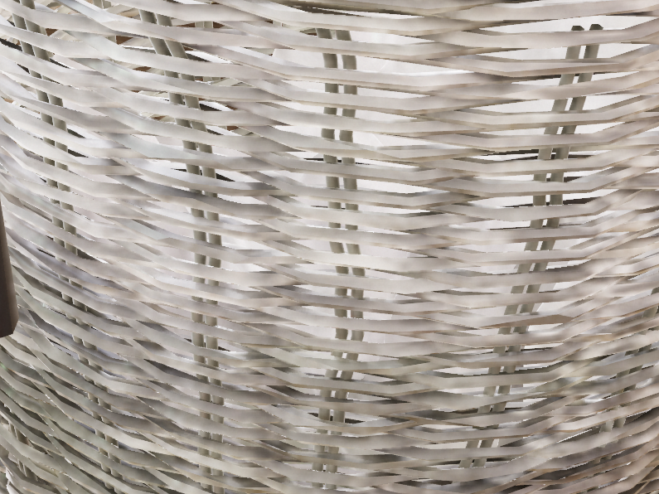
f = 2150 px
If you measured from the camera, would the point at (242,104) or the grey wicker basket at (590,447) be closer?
the point at (242,104)
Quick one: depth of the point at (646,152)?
0.411 metres
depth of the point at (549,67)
0.387 metres
